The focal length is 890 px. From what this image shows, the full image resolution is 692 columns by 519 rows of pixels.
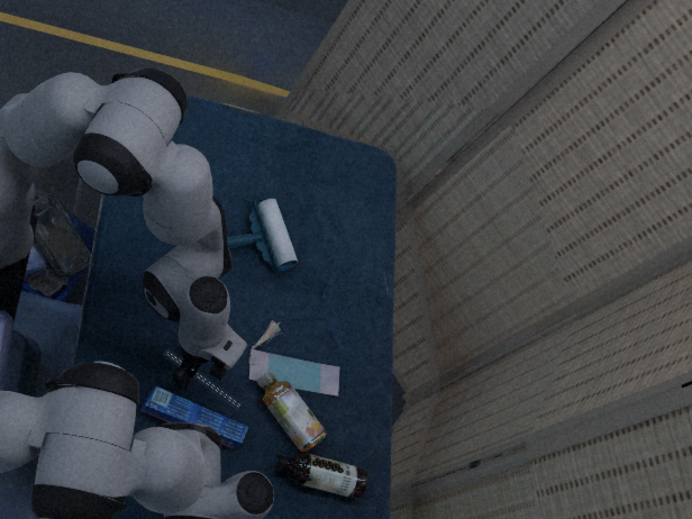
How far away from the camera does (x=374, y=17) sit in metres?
2.244

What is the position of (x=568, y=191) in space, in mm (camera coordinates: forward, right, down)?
(2046, 505, -154)

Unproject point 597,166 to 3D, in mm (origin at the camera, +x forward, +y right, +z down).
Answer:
(1961, 544, -201)

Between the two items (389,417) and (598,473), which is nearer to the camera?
(598,473)

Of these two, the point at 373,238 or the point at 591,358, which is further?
the point at 373,238

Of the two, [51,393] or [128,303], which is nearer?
[51,393]

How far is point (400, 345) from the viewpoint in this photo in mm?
2793

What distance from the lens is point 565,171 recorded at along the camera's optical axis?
6.663 feet

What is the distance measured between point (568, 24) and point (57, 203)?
141.1cm

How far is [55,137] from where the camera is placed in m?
1.340

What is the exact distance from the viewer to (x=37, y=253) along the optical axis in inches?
94.70

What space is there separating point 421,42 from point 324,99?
1.484 feet

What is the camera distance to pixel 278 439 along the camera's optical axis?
6.202ft

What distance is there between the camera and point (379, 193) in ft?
7.391

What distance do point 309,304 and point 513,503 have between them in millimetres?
626

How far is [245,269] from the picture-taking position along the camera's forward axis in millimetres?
2019

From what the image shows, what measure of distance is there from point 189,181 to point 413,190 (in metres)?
1.118
